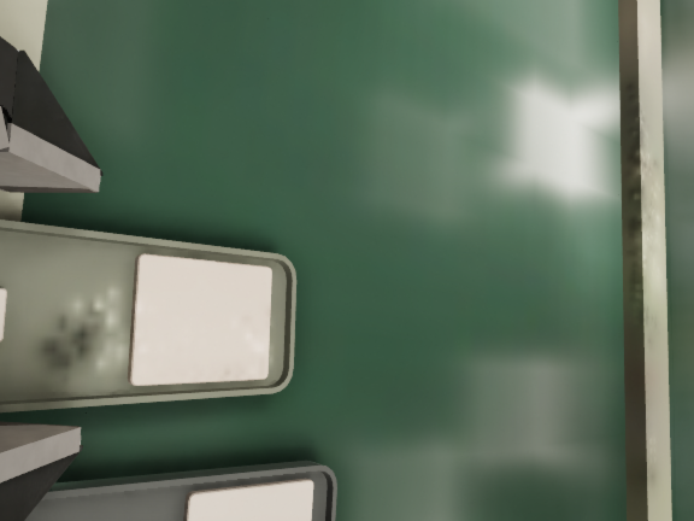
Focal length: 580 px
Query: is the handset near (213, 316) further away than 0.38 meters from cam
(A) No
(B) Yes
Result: A
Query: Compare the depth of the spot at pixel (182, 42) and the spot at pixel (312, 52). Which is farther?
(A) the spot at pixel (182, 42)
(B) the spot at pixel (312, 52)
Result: B
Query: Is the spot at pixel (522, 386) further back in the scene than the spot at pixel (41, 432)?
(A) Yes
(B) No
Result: A
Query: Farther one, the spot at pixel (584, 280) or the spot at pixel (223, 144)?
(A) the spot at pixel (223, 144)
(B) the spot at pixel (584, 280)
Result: B
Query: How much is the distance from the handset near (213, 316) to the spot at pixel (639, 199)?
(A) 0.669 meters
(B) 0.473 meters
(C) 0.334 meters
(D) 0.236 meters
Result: C
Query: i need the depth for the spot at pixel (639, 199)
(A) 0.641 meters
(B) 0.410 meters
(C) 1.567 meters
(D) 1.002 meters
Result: B
